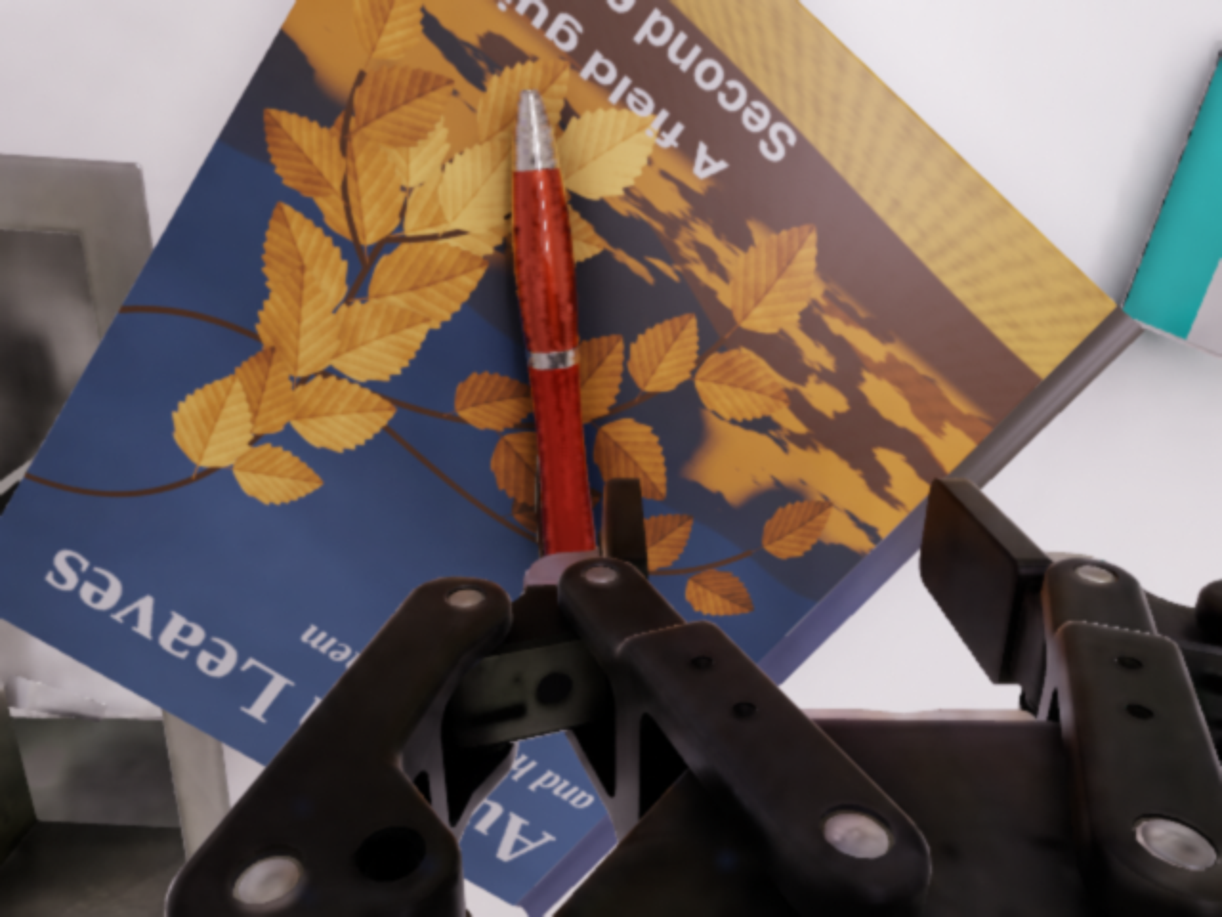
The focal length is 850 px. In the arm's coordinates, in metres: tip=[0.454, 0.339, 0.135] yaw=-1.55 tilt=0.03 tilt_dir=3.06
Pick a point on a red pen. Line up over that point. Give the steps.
Red pen: at (533, 226)
Going straight down, the gripper lands at: (748, 440)
Error right in the image ≈ -0.050 m
Error up in the image ≈ 0.053 m
Image right, in the arm's axes = (cos(yaw), sin(yaw)) = (cos(-1.55), sin(-1.55)) = (0.021, -1.000)
Image up, in the arm's axes = (-sin(yaw), cos(yaw)) = (1.000, 0.021)
Move = error right × image right + error up × image up = -0.050 × (0.021, -1.000) + 0.053 × (1.000, 0.021) = (0.052, 0.051) m
Target = tip + move = (0.454, 0.339) + (0.052, 0.051) = (0.506, 0.390) m
Length of the move = √(0.052² + 0.051²) = 0.073 m
Lined up already (within 0.02 m)? 0.073 ≥ 0.02, so no
